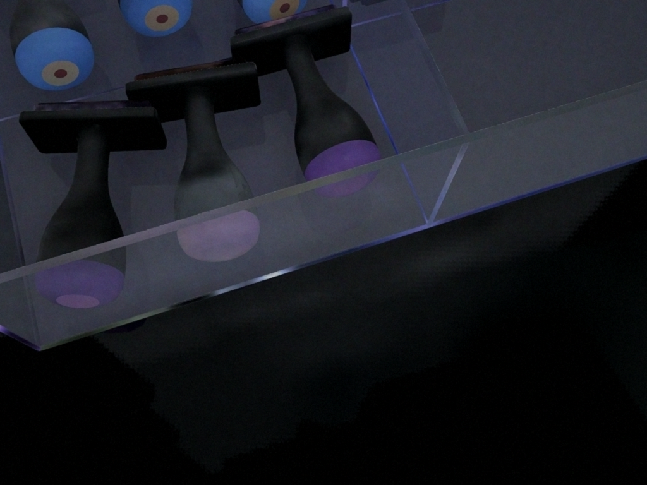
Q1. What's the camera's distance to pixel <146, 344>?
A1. 18.9 cm, roughly.

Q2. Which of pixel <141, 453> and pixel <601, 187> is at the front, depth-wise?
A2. Closer: pixel <141, 453>

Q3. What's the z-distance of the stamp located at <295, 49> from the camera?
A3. Around 20.6 cm.

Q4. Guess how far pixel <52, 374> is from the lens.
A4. 18.5 cm.

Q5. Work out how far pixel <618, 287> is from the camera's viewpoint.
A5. I'd estimate 19.8 cm.

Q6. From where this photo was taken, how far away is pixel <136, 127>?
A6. It's about 19.6 cm away.

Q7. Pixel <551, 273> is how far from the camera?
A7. It's about 19.9 cm away.

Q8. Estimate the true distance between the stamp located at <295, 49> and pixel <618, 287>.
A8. 12.0 cm or so.

